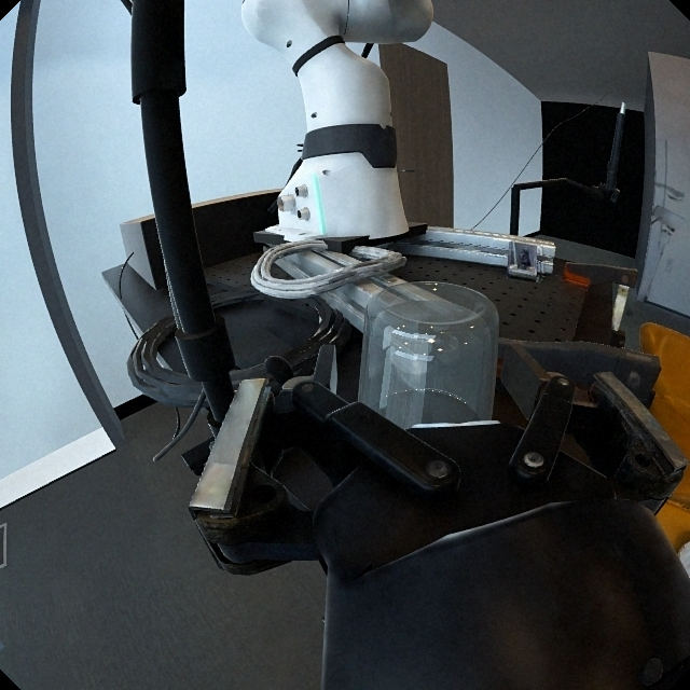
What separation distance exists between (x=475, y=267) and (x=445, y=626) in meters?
0.45

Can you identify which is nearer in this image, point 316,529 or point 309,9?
point 316,529

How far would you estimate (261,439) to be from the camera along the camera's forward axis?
0.356ft

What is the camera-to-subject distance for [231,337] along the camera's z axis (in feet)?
0.98

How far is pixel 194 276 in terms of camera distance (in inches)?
4.43

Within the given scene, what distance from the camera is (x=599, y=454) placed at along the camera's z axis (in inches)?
3.81

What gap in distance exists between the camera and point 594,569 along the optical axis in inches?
0.97

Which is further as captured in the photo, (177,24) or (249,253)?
(249,253)

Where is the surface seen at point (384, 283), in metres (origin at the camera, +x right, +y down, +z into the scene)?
(0.031, -0.050, 0.256)

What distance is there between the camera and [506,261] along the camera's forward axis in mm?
401

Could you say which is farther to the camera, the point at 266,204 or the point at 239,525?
the point at 266,204

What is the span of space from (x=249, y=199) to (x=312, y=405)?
54.2 centimetres

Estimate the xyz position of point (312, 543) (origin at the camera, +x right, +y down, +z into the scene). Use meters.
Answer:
(-0.008, 0.046, 0.065)

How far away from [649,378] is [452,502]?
164 mm

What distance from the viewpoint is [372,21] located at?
0.26 metres

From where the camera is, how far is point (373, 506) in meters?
0.07

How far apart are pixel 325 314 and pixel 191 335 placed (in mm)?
189
